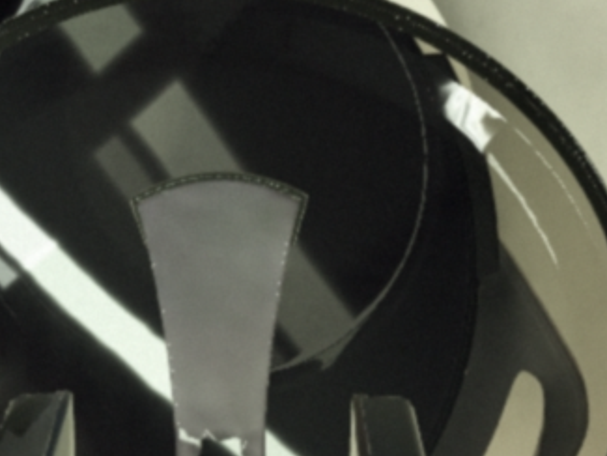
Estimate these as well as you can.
what is distance of point (x=581, y=109) to the camera
Answer:
Approximately 249 millimeters.
What distance separates point (x=238, y=320) from the camera?
Answer:
Approximately 162 millimeters.
So which is further, point (x=256, y=258) or point (x=518, y=32)?
Answer:
Point (x=518, y=32).
How far from the camera would you say point (x=28, y=402) is?
Answer:
Approximately 160 millimeters.
So how far away from us is point (x=253, y=415) in this picture?
Answer:
Approximately 163 millimeters.
Point (x=581, y=109) is how far from point (x=28, y=402)?
Answer:
Approximately 129 millimeters.
